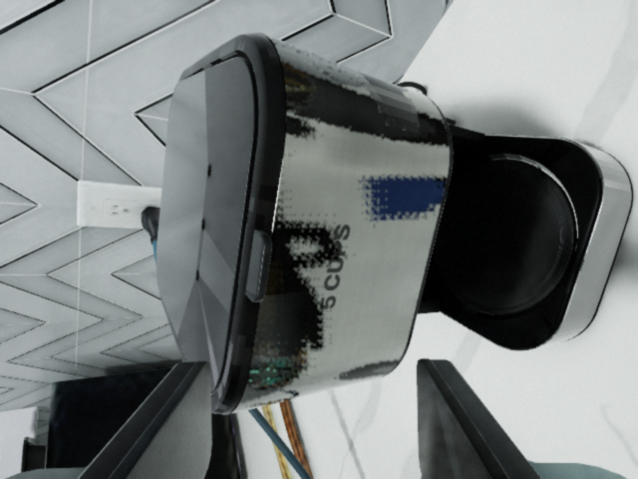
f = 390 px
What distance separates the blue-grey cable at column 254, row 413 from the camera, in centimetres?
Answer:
Around 42.0 centimetres.
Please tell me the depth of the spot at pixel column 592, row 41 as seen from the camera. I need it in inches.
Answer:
Close to 10.7 inches.
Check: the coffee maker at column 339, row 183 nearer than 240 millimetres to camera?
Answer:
Yes.
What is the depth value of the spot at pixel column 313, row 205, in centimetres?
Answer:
About 12.4 centimetres.
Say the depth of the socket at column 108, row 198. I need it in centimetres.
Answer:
45.1 centimetres from the camera.
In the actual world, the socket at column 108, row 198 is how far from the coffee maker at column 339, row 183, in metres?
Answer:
Best guess: 0.409 metres.
